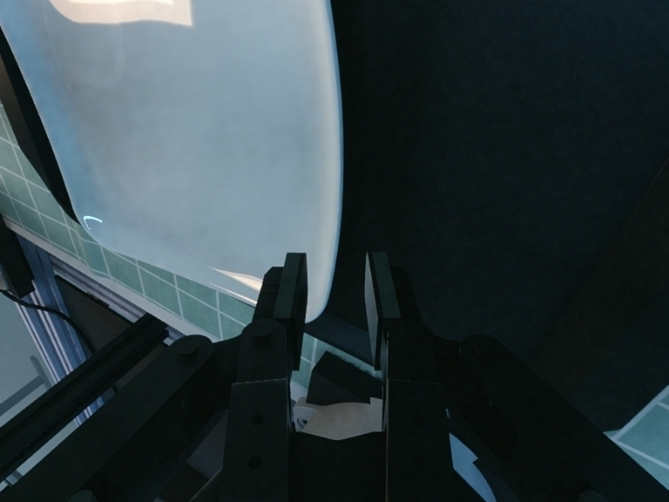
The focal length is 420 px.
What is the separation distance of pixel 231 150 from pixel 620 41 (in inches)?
7.36

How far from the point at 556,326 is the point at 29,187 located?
0.483m

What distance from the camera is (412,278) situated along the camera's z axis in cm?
24.0

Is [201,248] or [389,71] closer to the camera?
[389,71]

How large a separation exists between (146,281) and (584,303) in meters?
0.368

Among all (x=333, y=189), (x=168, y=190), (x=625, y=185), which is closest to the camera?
(x=625, y=185)

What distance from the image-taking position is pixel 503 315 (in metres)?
0.223

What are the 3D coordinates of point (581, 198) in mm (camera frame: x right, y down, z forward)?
(102, -22, 174)

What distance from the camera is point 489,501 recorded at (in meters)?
0.275

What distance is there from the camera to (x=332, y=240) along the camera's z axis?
22.2 cm

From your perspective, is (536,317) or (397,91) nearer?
(397,91)

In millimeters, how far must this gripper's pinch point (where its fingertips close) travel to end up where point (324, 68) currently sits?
95

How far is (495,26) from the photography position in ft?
0.515

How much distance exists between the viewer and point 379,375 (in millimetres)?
309

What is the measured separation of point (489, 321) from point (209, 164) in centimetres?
18.8

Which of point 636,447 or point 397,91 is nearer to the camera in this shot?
point 397,91

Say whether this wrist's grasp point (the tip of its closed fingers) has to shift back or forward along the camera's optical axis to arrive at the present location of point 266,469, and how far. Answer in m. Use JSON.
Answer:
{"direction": "back", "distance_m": 0.074}

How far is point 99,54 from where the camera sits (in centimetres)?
25.5

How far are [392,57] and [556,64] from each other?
6.4cm

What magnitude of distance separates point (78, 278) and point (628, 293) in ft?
2.149

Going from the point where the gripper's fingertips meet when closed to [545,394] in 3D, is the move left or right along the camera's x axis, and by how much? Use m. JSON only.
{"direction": "right", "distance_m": 0.048}

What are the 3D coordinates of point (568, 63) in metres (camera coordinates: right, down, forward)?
(0.084, -0.068, 0.152)

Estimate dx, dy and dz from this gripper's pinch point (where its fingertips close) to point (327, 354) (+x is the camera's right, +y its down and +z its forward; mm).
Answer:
(-6, 66, 168)

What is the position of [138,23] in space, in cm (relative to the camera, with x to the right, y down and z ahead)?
(-10.6, -12.3, 22.8)

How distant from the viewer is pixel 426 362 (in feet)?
0.344

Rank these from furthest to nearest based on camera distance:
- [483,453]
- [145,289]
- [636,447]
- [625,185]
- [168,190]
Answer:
[145,289], [168,190], [636,447], [625,185], [483,453]

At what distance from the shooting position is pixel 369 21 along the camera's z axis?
0.583 ft
